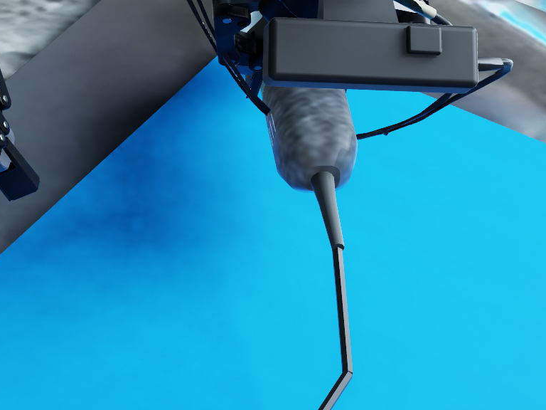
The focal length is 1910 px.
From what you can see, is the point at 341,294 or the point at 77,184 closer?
the point at 341,294

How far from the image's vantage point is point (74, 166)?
1.32 m

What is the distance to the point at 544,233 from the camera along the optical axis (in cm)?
126.9

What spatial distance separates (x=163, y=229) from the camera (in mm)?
1246

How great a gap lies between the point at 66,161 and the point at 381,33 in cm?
32.5

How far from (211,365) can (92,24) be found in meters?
0.39

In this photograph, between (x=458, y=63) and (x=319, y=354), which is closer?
(x=458, y=63)

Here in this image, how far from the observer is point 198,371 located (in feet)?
3.78

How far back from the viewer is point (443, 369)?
1167 millimetres

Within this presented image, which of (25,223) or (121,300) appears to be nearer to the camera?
(121,300)

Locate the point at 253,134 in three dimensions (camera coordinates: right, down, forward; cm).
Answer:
(-1.4, -4.9, 132.6)

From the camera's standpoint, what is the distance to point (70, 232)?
123.8cm

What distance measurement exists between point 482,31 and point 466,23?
0.01 metres

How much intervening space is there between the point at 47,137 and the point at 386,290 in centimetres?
28.5

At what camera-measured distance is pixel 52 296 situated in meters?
1.19

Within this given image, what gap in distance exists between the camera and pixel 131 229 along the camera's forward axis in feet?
4.08

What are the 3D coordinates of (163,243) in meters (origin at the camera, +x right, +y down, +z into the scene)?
(-0.071, 0.025, 1.236)
